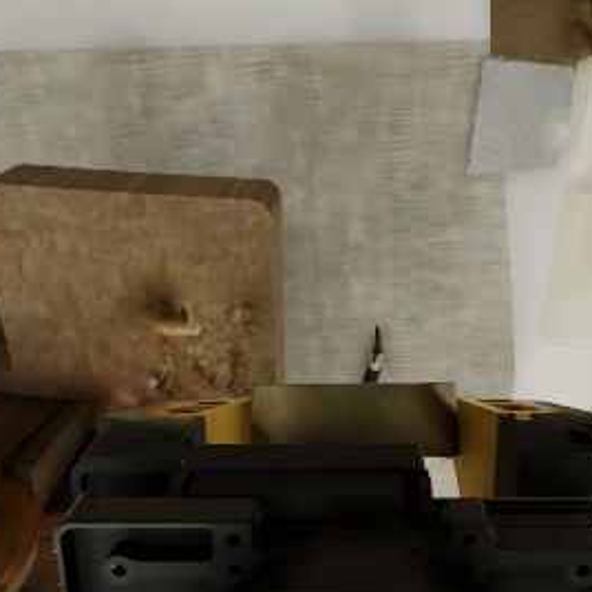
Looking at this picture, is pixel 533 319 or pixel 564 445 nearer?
pixel 564 445

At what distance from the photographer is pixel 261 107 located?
1.540 ft

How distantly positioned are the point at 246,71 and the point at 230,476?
412 mm

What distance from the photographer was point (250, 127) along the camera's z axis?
0.48 metres

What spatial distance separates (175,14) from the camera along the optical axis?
0.44 m

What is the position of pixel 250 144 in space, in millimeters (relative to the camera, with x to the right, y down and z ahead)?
(-39, -137, 490)

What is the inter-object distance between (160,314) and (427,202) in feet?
1.00

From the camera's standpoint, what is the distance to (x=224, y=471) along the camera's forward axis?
10.9 centimetres

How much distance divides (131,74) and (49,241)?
0.24 metres

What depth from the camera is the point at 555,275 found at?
0.54m

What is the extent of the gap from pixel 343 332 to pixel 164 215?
365 mm

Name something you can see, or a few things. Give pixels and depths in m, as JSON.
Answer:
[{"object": "flat grey square", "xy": [522, 138], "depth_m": 0.458}]

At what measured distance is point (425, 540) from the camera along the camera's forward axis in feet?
0.32

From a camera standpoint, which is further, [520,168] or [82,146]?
[82,146]

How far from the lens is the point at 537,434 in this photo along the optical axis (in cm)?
12.1

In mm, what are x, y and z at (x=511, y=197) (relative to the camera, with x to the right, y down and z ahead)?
(207, -95, 496)

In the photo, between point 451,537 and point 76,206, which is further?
point 76,206

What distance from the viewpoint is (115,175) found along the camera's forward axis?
283 millimetres
